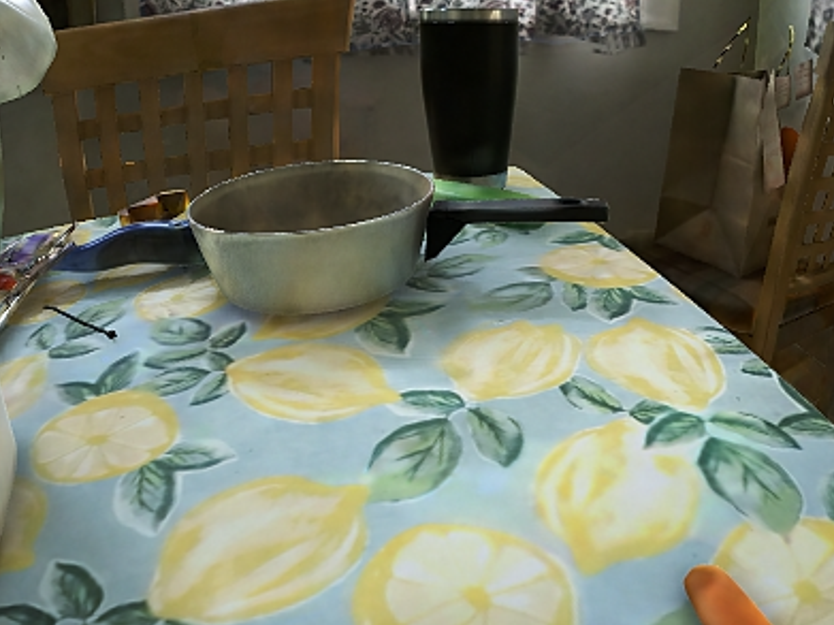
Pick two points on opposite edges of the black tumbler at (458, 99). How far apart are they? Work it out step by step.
Real span ≈ 8.1 cm
Opposite edges: (422, 99), (516, 99)
Apparent span = 516 − 422 = 94 px
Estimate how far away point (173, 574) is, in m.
0.22
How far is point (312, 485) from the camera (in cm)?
25.9
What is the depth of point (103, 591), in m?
0.21
